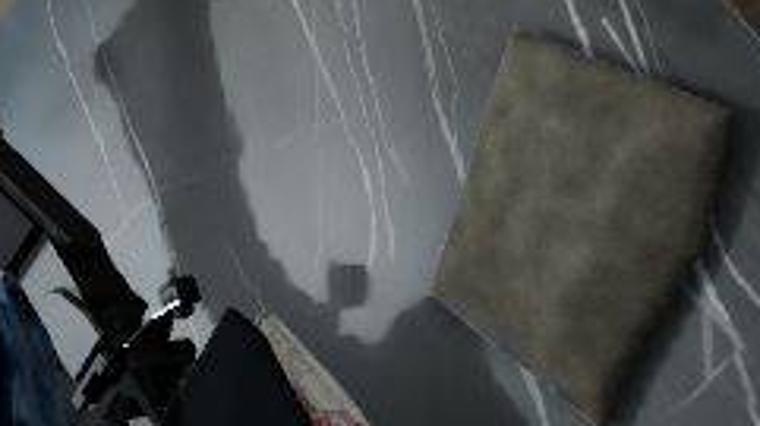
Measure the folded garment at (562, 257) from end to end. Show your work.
True span ≈ 24.9 cm
Edge pixels: (522, 365), (632, 72)
Span in the image = √((632 - 522)² + (365 - 72)²) = 313 px
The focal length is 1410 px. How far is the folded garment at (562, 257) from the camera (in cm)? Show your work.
Distance from the camera = focal length × true span / span in the image = 1410 × 24.9 / 313 = 112.2 cm
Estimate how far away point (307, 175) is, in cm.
129.2
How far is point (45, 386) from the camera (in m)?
1.43
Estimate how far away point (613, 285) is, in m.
1.06
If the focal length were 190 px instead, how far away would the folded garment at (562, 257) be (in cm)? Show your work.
Distance from the camera = focal length × true span / span in the image = 190 × 24.9 / 313 = 15.1 cm
